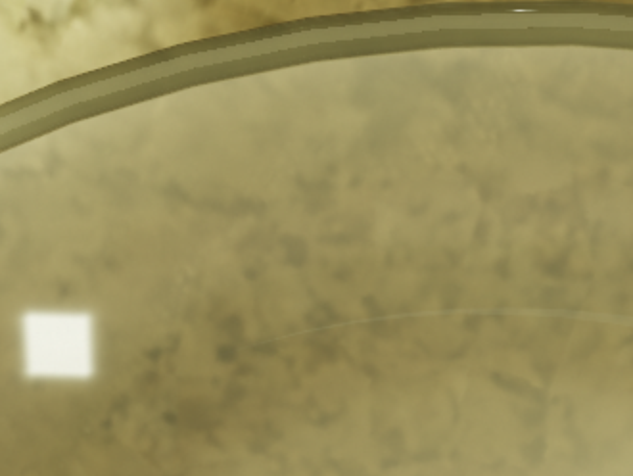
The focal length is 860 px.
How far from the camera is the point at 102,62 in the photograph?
0.199m

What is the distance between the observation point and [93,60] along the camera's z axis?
199 mm

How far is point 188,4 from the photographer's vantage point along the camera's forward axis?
0.639 ft

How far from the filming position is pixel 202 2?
19.4 cm
